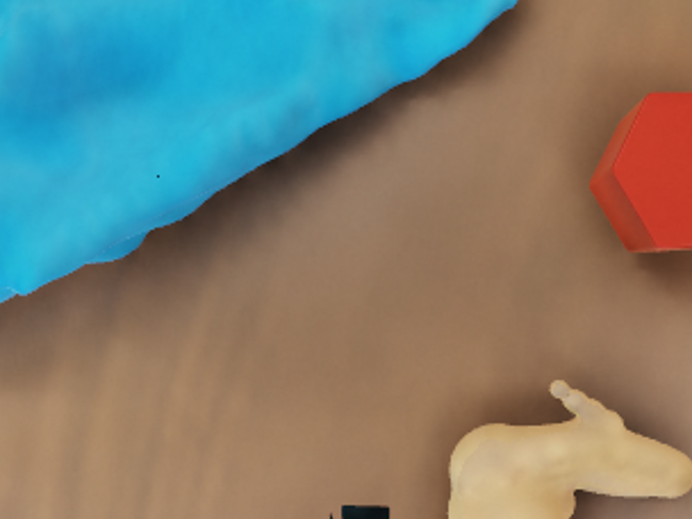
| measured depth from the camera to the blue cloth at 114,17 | 15.2 centimetres |
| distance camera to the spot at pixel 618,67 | 14.8 centimetres |
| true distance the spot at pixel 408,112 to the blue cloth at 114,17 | 7.4 centimetres |
